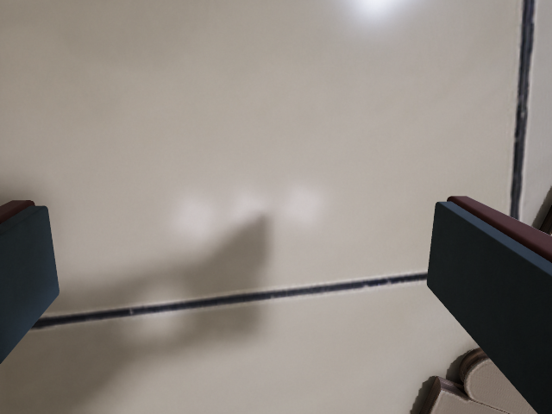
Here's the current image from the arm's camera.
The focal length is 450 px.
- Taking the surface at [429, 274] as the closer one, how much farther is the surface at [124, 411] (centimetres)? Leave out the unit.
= 10.8
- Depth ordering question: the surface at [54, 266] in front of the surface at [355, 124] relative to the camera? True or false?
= True.
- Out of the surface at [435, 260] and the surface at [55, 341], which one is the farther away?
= surface at [55, 341]
